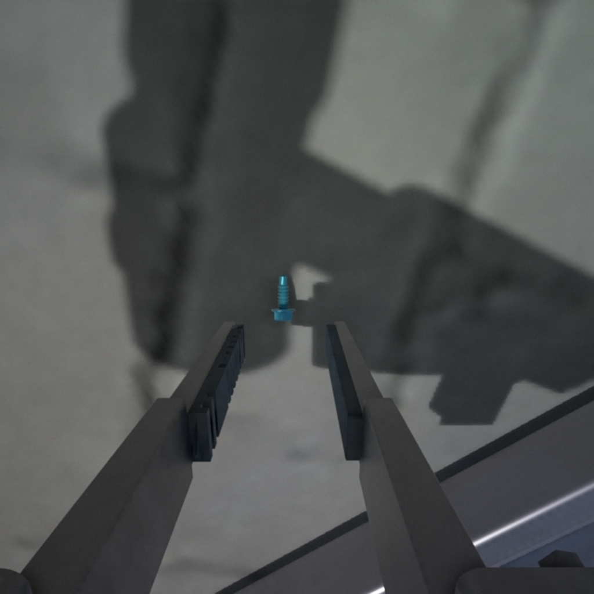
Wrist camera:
How far away from the viewer does the spot at (x=369, y=511) sit?
=> about 6.3cm
Along the viewing direction, how far away is the blue screw seen at (x=283, y=305)?
=> about 15.1cm
How much more distant than the spot at (x=327, y=330) is the spot at (x=547, y=497)?
=> about 2.3cm
the depth at the spot at (x=80, y=521)?
=> about 4.2cm
Distance between the spot at (x=327, y=330) and the blue screw seen at (x=283, y=305) please
=> about 3.9cm
How far into the scene is the spot at (x=533, y=489), counting from the camera?
=> about 14.5cm
Looking at this photo, what's the depth of the spot at (x=550, y=506)?
=> about 13.7cm
